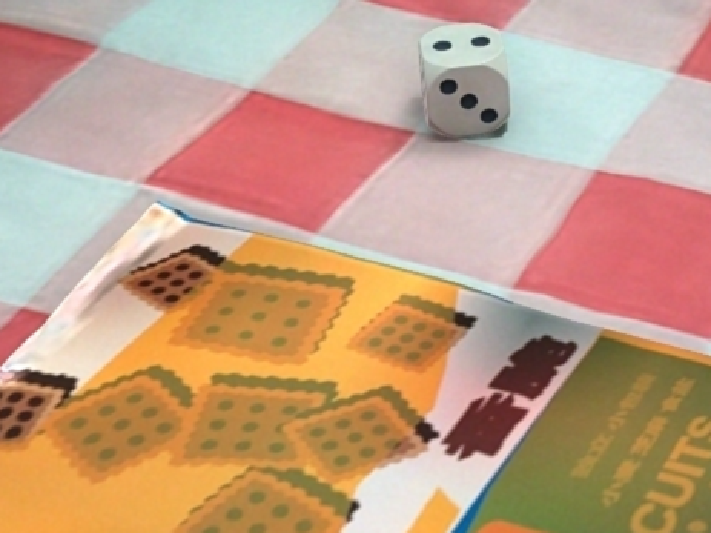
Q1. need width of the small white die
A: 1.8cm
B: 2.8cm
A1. A: 1.8cm

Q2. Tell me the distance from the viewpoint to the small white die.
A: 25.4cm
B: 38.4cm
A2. B: 38.4cm

